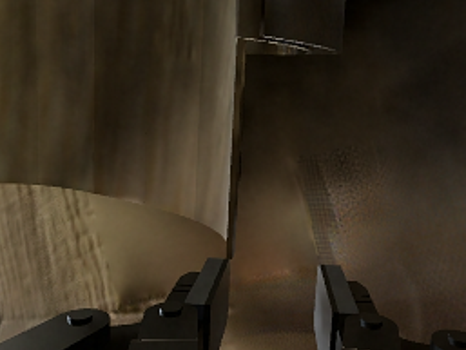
The spot at (176, 144) closer than 200 millimetres to the fingertips? Answer: yes
What direction, left or right, puts the gripper in line with the spot at (207, 238)? Reply in plain English. Answer: Left, I think.
Is the spot at (207, 238) beyond where the jaws end up after a 59 millimetres advance along their pointing direction? Answer: yes
